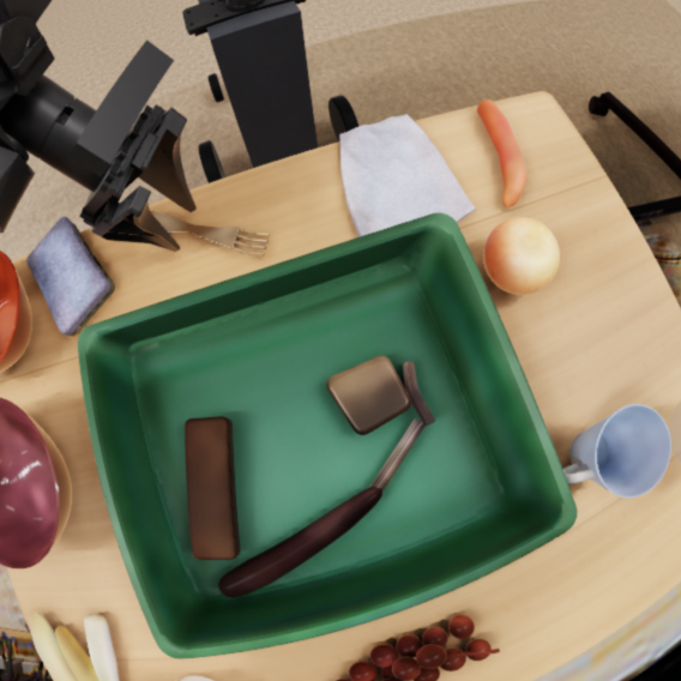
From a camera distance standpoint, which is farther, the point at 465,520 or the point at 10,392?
the point at 10,392

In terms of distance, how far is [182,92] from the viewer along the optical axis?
101.3 cm

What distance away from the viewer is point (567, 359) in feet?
1.19

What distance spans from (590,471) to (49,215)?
4.072 ft

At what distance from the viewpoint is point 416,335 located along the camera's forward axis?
37.4cm

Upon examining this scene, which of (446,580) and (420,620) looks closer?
(446,580)

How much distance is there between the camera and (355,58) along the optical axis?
1010 mm

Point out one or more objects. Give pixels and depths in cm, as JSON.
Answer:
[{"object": "blue cup", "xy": [633, 435], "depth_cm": 30.7}, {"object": "metal utensil", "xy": [221, 239], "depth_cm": 40.0}]

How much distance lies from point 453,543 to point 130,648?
32.6cm

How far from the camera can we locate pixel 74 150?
20.3cm

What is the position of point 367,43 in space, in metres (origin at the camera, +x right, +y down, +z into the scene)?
(0.065, -0.840, 1.023)

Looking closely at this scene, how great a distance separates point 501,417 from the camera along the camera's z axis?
32.2cm

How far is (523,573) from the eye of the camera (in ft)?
1.07

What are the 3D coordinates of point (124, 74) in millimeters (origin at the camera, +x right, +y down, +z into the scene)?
(-140, -154, 208)

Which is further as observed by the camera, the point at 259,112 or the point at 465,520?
the point at 259,112

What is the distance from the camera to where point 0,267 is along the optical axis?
0.37 meters

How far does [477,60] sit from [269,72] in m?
0.75

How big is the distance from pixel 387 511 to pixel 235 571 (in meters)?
0.13
